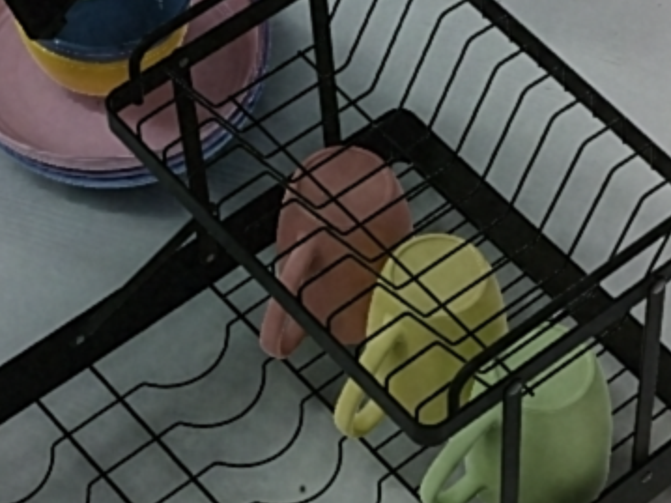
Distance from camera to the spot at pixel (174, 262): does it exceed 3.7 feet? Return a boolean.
true
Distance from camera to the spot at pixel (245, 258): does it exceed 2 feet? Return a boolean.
true
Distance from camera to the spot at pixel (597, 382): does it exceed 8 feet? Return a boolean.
false
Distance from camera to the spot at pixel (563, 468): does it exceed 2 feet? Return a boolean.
true
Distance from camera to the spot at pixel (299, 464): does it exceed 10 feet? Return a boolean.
false
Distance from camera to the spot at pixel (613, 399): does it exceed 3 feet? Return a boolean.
true
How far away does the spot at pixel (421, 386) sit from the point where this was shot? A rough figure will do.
5 feet
